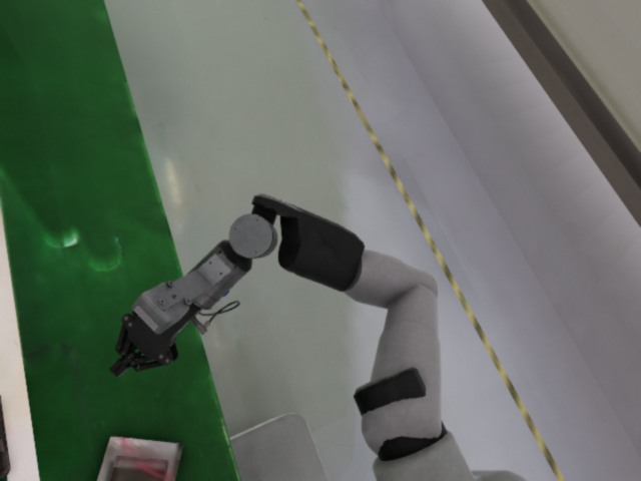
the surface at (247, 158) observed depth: 2.11 metres.
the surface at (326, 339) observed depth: 1.83 metres.
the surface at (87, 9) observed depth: 1.14 metres.
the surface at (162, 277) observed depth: 0.89 metres.
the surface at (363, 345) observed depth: 1.89 metres.
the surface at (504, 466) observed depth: 1.91 metres.
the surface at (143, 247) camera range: 0.90 metres.
